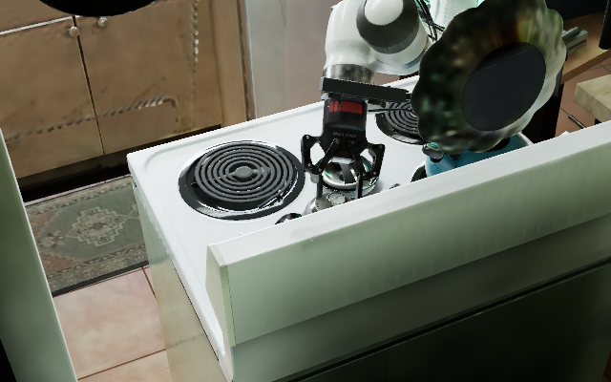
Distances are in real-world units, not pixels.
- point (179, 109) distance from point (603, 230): 1.86 m.
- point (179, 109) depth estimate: 3.03 m.
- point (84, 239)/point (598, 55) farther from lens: Point (84, 239).
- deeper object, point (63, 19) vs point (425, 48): Point (63, 19).
